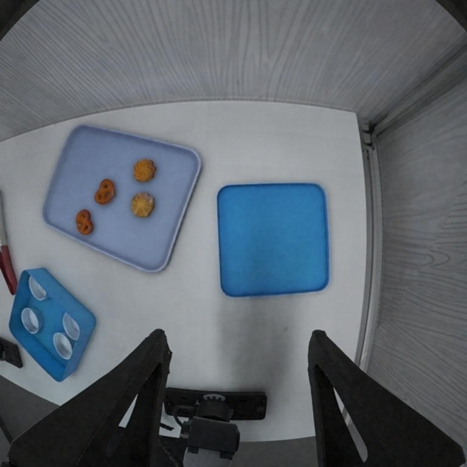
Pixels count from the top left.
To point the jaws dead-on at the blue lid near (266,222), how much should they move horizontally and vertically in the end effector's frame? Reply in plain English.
Aligning the claw with the blue lid near (266,222) in gripper coordinates takes 1.8 in to the right and 3.0 in down.
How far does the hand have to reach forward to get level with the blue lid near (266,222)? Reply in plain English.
The blue lid: 11.6 in.
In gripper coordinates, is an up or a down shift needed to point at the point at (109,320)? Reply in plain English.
In gripper coordinates, the vertical direction toward the point at (109,320) is down.
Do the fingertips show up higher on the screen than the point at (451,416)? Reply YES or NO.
YES.
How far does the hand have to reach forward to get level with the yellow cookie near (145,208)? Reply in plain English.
The yellow cookie near (145,208): 11.5 in.
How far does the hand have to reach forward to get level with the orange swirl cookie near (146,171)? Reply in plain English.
The orange swirl cookie near (146,171): 12.6 in.
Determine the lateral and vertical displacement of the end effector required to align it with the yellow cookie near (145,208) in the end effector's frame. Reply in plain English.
To center the yellow cookie near (145,208) on the tool axis, the gripper moves 6.2 in to the left and 2.0 in down.
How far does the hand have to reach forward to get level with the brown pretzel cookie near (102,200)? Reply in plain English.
The brown pretzel cookie near (102,200): 11.7 in.
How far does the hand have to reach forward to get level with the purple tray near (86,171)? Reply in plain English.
The purple tray: 13.3 in.
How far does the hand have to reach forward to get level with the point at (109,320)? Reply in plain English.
The point at (109,320): 8.0 in.
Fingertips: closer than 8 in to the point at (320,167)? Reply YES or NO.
NO
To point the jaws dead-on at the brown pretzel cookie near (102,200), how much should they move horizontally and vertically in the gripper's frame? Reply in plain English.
Move the gripper 9.6 in to the left and 1.5 in down.
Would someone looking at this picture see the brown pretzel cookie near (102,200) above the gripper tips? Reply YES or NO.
YES.
